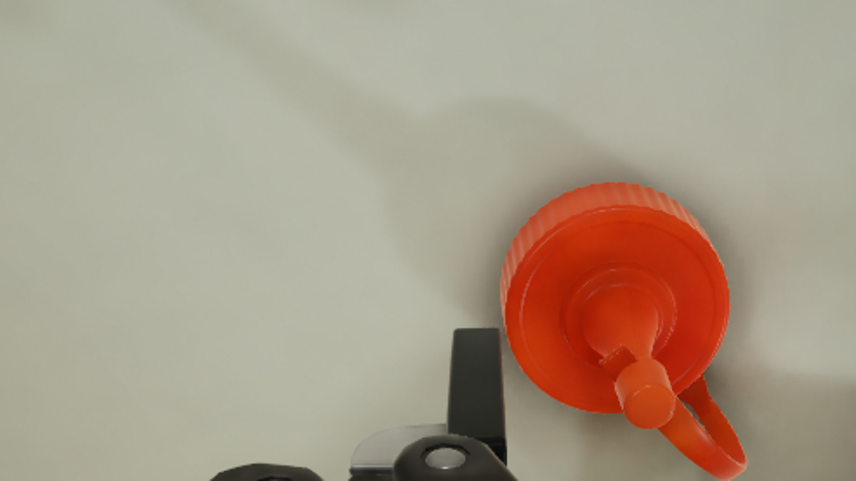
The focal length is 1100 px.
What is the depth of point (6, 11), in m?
0.193
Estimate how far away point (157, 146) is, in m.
0.203
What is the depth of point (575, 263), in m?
0.196
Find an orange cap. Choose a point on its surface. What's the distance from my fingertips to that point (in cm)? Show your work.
Where the fingertips would meet: at (680, 372), depth ≈ 17.0 cm
Orange cap: at (618, 271), depth ≈ 19.3 cm
Forward = object depth − fingertip depth = 19.3 − 17.0 = 2.3 cm
Right of the fingertips ≈ -0.6 cm
Down from the fingertips ≈ -1.8 cm
Straight-line distance = √(forward² + right² + down²) = √(2.3² + (-0.6)² + (-1.8)²) = 3.0 cm
